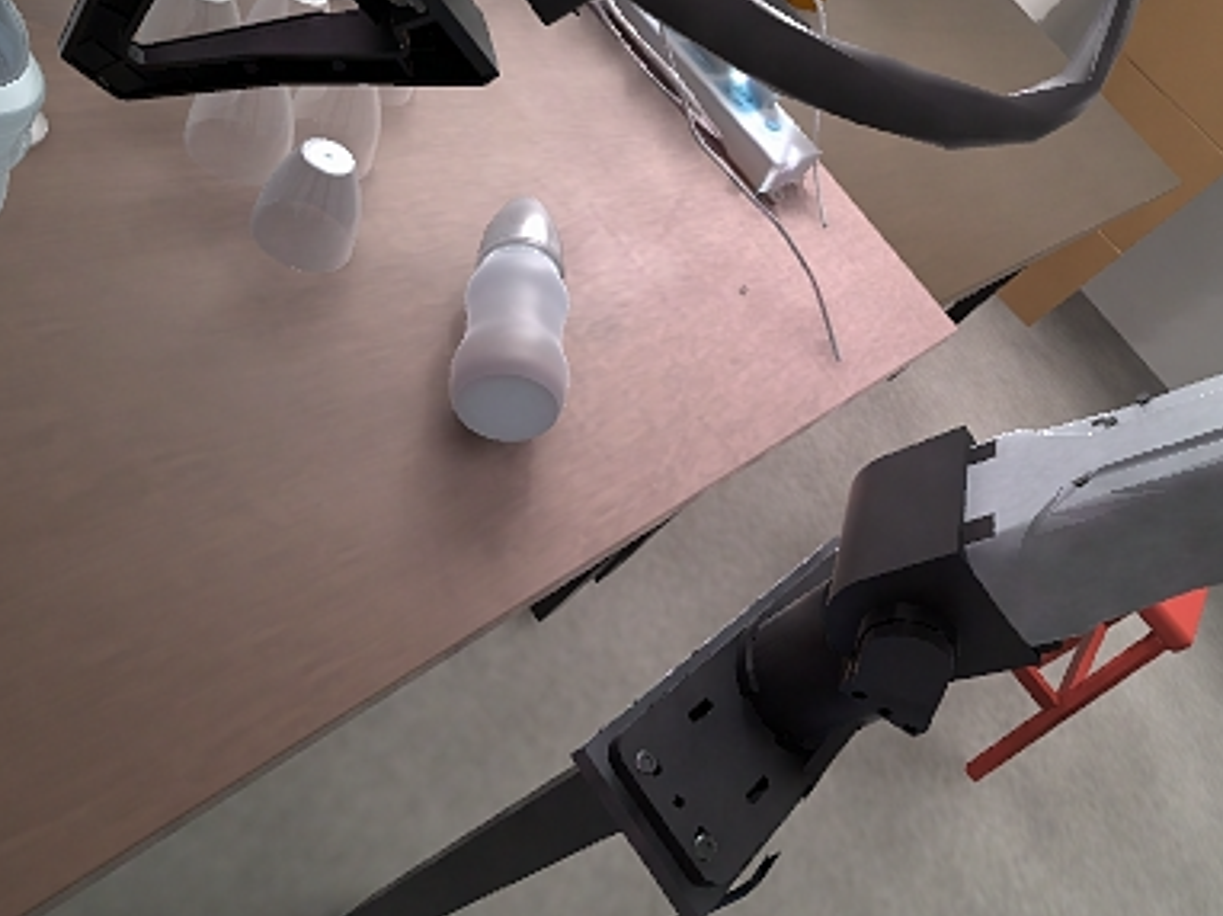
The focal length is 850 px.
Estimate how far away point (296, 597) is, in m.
0.308
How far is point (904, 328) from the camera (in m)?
0.680
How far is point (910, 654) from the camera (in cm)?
29.2
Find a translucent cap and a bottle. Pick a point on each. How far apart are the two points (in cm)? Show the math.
Translucent cap: pixel (292, 222), depth ≈ 36.8 cm
Bottle: pixel (513, 373), depth ≈ 35.6 cm
Difference across the image ≈ 11.9 cm
Depth difference = 36.8 - 35.6 = 1.2 cm
Distance = √(difference across the image² + depth difference²) = √(11.9² + 1.2²) = 12.0 cm
